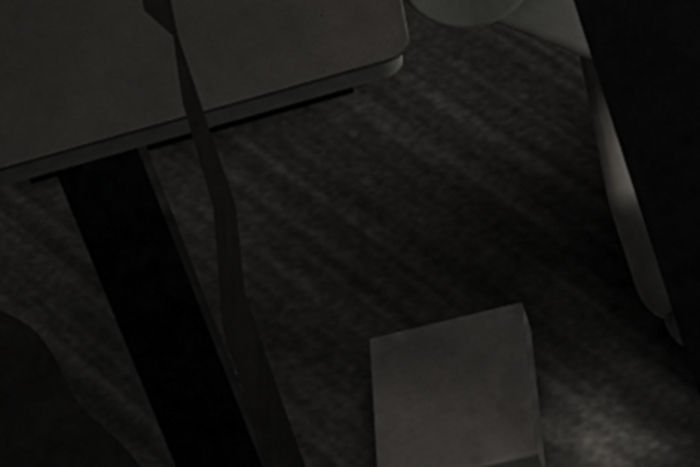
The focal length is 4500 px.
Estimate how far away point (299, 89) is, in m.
4.024
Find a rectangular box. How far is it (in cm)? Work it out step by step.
Position in the image: (470, 418)
Edge pixels: (374, 429), (537, 390)
Apparent size = √((537 - 374)² + (429 - 390)²) = 168 px
Real size ≈ 17.5 cm
Distance = focal length × real size / apparent size = 4500 × 17.5 / 168 = 468.8 cm
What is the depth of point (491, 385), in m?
4.709
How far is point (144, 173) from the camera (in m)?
4.182
